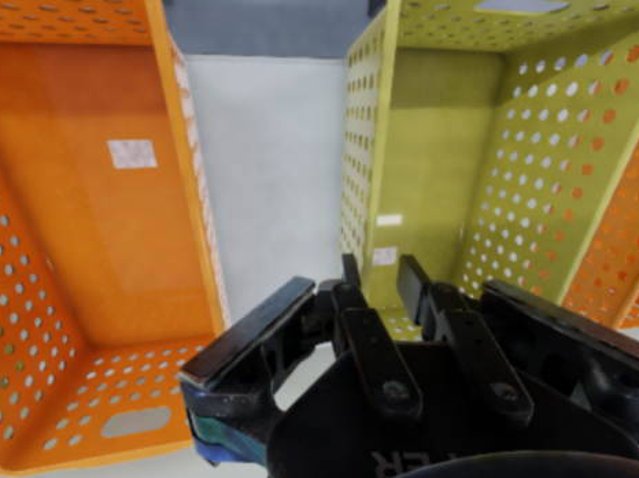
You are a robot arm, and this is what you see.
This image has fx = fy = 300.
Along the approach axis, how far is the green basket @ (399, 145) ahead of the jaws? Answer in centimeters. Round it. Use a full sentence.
Moving straight along its axis, the tool tip reaches the level of the green basket @ (399, 145) after 13 cm.
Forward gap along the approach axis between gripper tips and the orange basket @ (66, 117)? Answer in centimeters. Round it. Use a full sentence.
The remaining forward travel before the fingers are even with the orange basket @ (66, 117) is 8 cm.
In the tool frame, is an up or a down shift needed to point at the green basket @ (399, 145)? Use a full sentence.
In the gripper's frame, the vertical direction toward the green basket @ (399, 145) is up.
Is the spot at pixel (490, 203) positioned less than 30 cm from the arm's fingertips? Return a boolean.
True
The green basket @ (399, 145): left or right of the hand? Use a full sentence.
To reach the green basket @ (399, 145), the hand has to go right.
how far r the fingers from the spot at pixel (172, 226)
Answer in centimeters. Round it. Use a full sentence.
Right now, the spot at pixel (172, 226) is 19 cm from the gripper tips.
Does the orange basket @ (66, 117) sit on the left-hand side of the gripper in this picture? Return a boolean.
True
